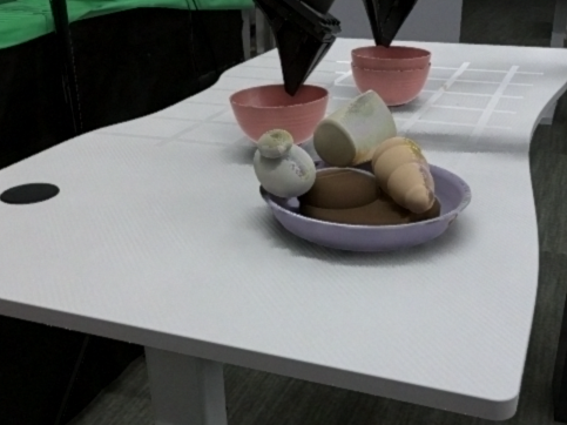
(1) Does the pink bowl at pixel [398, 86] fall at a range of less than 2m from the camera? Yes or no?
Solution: Yes.
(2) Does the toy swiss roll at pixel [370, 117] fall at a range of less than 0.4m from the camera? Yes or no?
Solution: No.
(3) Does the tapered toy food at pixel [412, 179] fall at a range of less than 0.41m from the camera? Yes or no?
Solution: No.
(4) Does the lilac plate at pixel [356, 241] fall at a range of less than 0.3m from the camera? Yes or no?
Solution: No.
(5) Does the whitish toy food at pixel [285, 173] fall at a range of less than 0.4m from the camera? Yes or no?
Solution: No.
